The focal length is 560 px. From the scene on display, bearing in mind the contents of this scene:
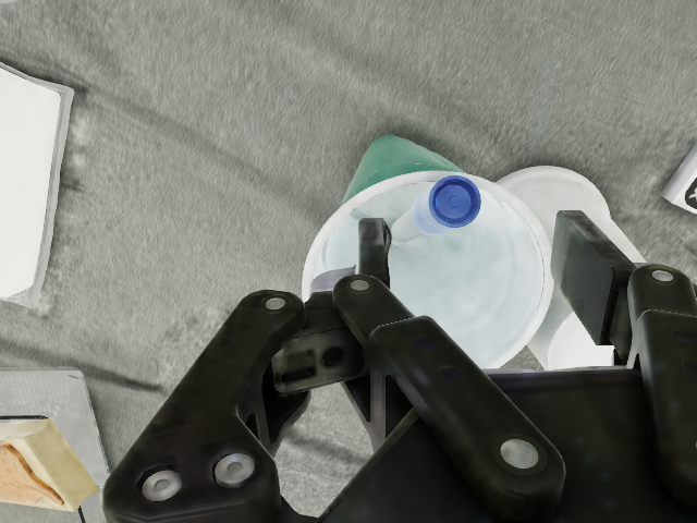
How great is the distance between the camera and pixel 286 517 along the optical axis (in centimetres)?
8.2

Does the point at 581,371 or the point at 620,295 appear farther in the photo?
the point at 620,295

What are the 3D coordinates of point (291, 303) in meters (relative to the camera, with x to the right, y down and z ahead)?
(-0.012, 0.009, 0.118)

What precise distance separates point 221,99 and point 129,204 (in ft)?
0.28

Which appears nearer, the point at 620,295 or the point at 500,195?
the point at 620,295

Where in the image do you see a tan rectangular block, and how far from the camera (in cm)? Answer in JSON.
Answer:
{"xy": [40, 474], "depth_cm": 31.6}

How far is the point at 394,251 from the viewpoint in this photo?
12.82 inches

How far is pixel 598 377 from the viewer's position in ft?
0.32

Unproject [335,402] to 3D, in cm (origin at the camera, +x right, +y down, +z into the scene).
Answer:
(-0.9, 10.1, 40.1)

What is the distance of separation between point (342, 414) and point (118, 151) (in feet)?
0.76

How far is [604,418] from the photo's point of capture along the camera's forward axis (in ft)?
0.29

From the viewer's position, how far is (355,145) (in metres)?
0.32

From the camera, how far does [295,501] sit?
0.45 metres

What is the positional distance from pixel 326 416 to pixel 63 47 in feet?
0.94

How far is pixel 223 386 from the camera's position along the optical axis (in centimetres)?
9.4

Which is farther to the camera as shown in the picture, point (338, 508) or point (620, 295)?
point (620, 295)

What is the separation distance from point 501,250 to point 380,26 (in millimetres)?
131

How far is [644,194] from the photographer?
332 millimetres
